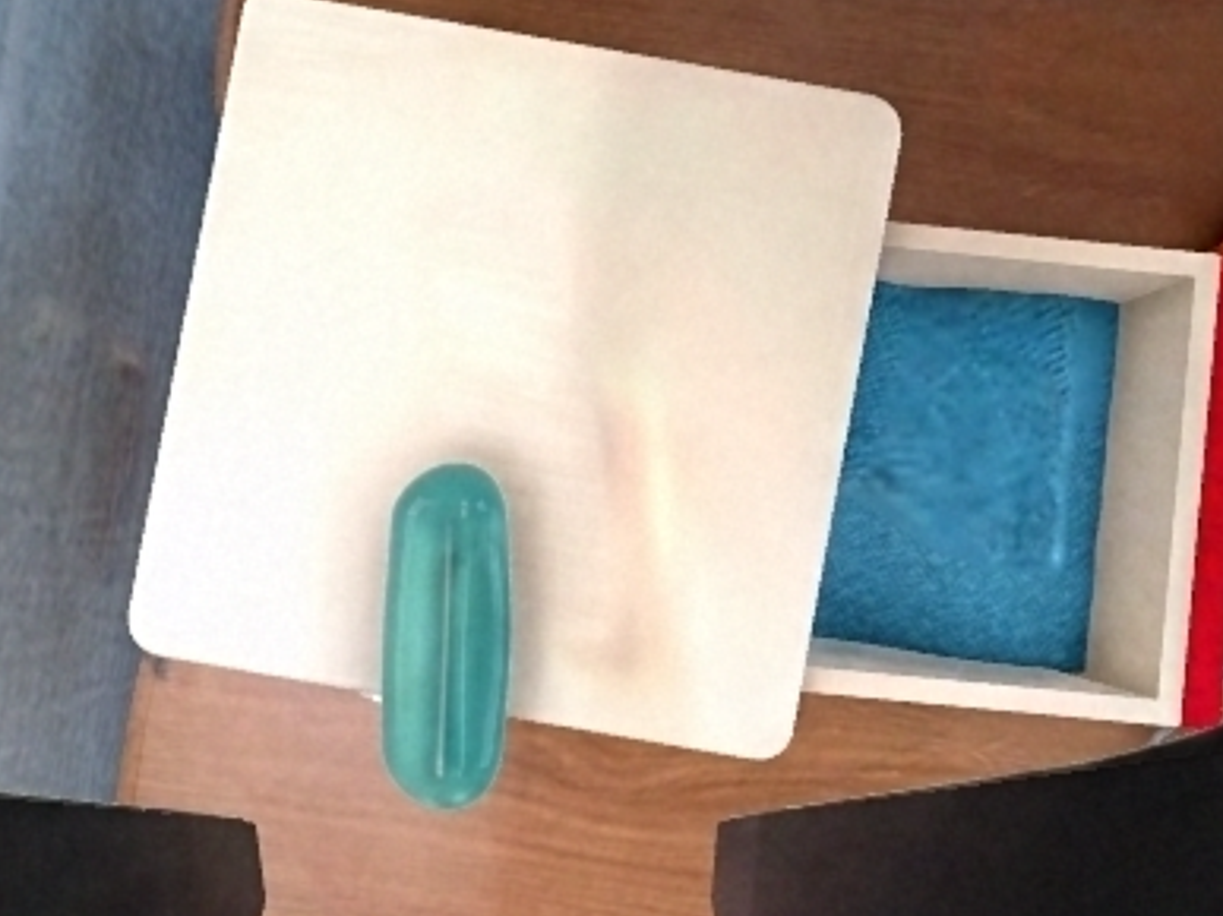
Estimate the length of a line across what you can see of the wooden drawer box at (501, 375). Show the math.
Actual size: about 14.7 cm
Edge pixels: (183, 317), (846, 438)
Apparent size = sqrt((846 - 183)^2 + (438 - 317)^2) = 674 px
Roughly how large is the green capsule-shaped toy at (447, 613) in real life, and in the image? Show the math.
Actual size: about 6.5 cm
Edge pixels: (447, 461), (447, 811)
Apparent size = 811 - 461 = 350 px
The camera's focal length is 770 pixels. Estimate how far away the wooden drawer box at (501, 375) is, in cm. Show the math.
Depth = focal length * actual size / apparent size = 770 * 14.7 / 674 = 16.8 cm
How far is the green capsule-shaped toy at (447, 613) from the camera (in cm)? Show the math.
Depth = focal length * actual size / apparent size = 770 * 6.5 / 350 = 14.3 cm
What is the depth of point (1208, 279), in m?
0.185
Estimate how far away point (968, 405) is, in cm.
20.8
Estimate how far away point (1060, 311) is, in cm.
20.6
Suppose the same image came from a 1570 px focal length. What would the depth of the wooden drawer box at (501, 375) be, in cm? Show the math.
Depth = focal length * actual size / apparent size = 1570 * 14.7 / 674 = 34.2 cm
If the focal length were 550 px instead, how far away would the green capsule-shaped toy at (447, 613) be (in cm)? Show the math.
Depth = focal length * actual size / apparent size = 550 * 6.5 / 350 = 10.2 cm
